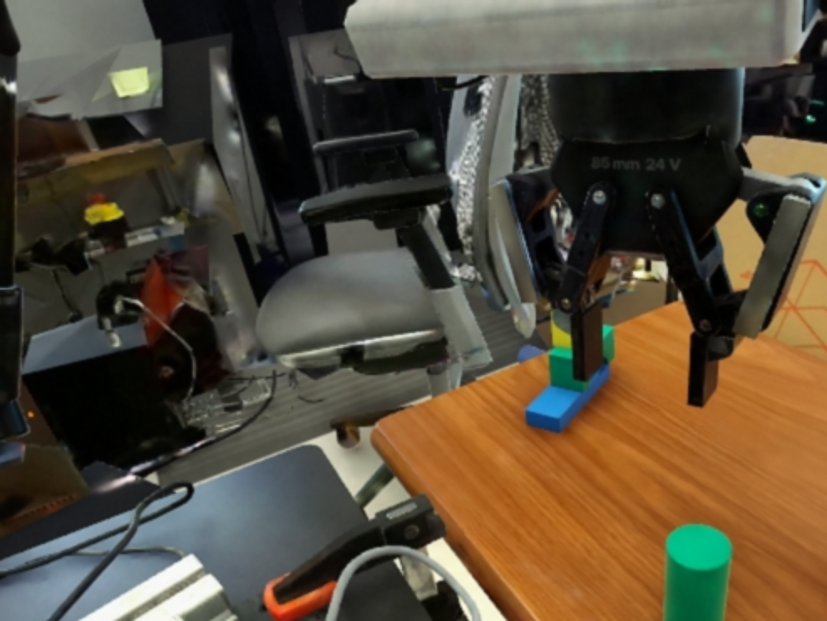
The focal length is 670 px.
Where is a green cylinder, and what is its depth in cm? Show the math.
Pixel: (685, 598)
Opposite edges: (664, 587), (727, 590)
Size in pixels = sqrt((727 - 664)**2 + (590 - 587)**2) = 63 px
Actual size ~ 2.9 cm
Distance from the camera = focal length * actual size / size in pixels = 670 * 2.9 / 63 = 30.8 cm
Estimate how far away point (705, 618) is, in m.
0.318
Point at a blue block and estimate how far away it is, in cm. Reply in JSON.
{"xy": [554, 414], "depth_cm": 50.0}
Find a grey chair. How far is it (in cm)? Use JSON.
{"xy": [384, 317], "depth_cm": 131.3}
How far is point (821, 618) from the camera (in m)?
0.344
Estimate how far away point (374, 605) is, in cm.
39.5
